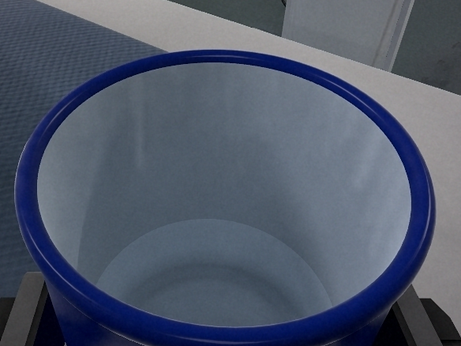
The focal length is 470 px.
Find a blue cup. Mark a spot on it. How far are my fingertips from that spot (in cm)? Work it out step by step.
Where the fingertips would meet: pixel (212, 292), depth ≈ 11.6 cm
Blue cup: pixel (232, 257), depth ≈ 16.0 cm
Ahead = object depth − fingertip depth = 16.0 − 11.6 = 4.4 cm
Right of the fingertips ≈ 1.0 cm
Down from the fingertips ≈ 0.3 cm
Distance = √(ahead² + right² + down²) = √(4.4² + 1.0² + 0.3²) = 4.5 cm
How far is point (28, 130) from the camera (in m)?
0.285
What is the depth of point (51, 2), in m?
0.471
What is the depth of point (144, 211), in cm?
13.8
